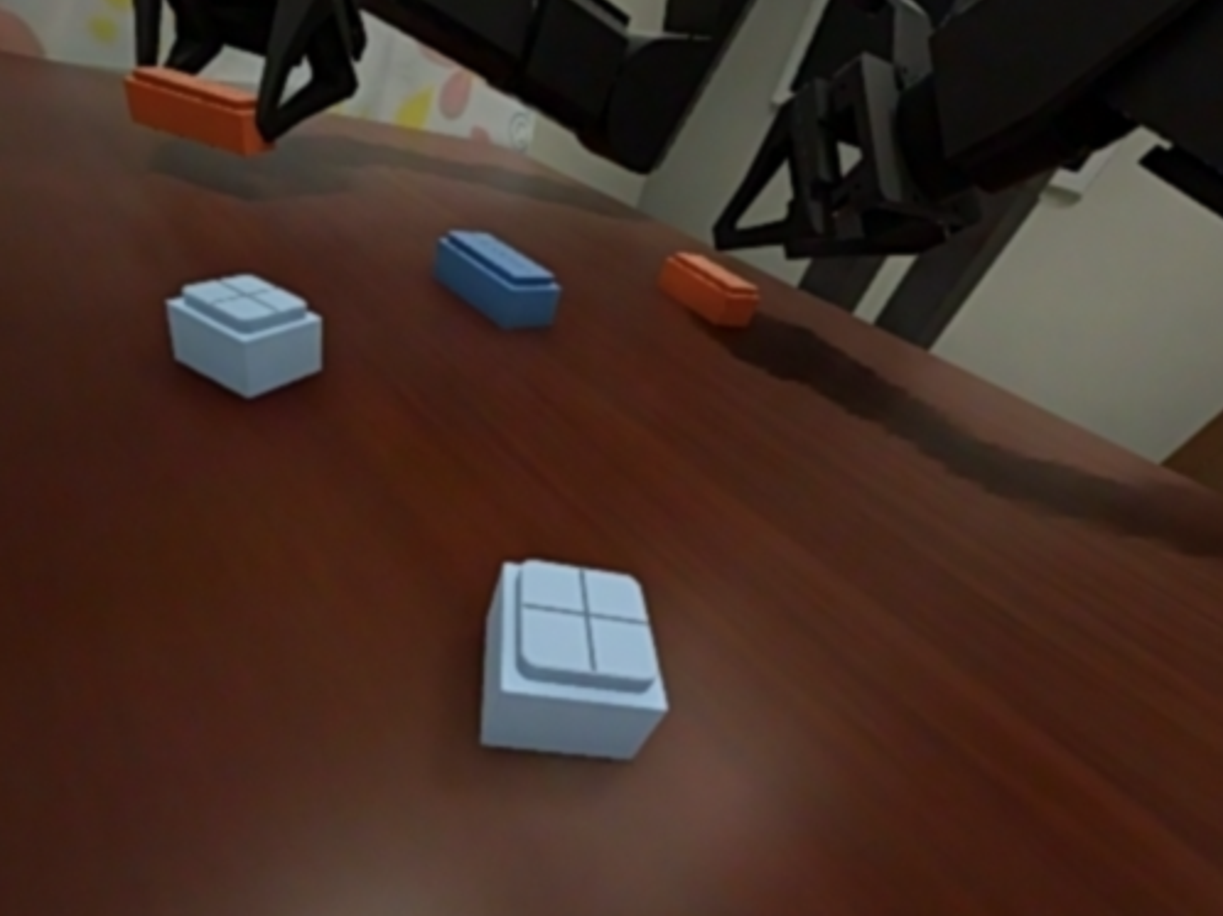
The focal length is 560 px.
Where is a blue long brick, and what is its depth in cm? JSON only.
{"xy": [497, 291], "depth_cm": 26.6}
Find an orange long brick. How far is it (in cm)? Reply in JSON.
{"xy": [229, 111], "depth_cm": 28.9}
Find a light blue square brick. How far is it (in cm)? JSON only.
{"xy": [256, 320], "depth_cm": 16.7}
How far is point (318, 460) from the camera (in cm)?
16.2
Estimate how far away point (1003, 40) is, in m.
0.214
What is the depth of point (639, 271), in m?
0.419
